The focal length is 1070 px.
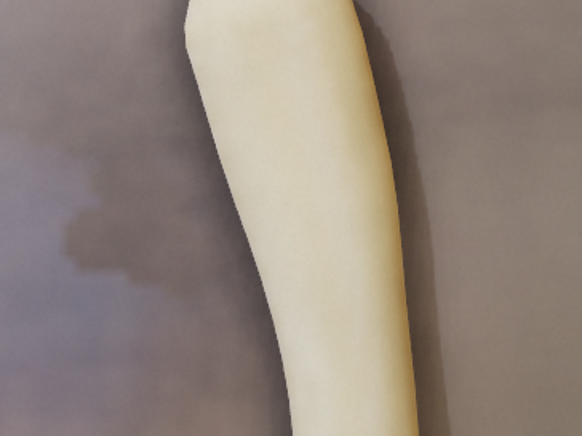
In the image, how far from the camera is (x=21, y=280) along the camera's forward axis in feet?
0.691

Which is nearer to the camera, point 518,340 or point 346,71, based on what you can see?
point 346,71

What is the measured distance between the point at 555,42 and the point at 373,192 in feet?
0.176

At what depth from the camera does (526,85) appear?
0.217 m

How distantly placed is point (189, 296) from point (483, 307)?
2.43 inches

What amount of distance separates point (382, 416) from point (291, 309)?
27 millimetres

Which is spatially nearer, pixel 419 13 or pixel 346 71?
pixel 346 71

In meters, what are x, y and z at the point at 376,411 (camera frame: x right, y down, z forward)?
(0.016, 0.036, 0.200)

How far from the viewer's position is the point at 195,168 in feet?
0.692

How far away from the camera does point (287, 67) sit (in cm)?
18.2

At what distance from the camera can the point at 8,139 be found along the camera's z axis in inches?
8.06

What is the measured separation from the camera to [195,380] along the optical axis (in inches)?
8.67

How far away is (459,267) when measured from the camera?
0.223 m

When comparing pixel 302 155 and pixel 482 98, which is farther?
pixel 482 98

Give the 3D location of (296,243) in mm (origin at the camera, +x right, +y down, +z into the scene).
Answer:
(1, 5, 193)

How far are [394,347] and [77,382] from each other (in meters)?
0.065

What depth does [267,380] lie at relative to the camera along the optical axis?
222 millimetres
